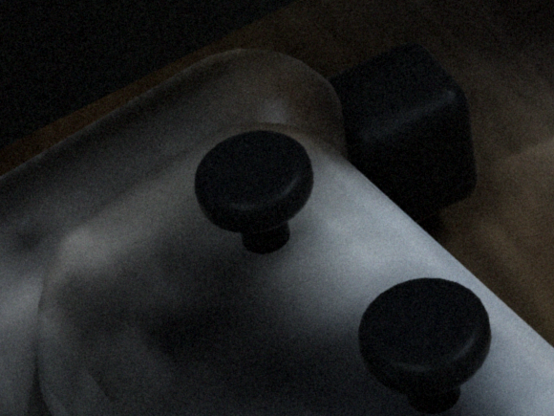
1. How far from the camera would you say the spot at <53, 192> is? (Unit: meters)
0.341 metres
2. What's the 3D distance the spot at <178, 180> to the spot at <53, 192>? (Unit: meters)
0.020 metres
3. From where this photo was taken, how far away is the spot at <219, 73>? (Unit: meters)
0.354 metres
4. Seen from the camera, which is farther off, the spot at <478, 313> or the spot at <265, 54>?
The spot at <265, 54>
5. Measure the spot at <478, 313> to the spot at <300, 351>, straight line. (Unit: meters)
0.032 metres
6. How far into the scene is the spot at <21, 396>, counting from the camera? (Unit: meters)
0.335 metres
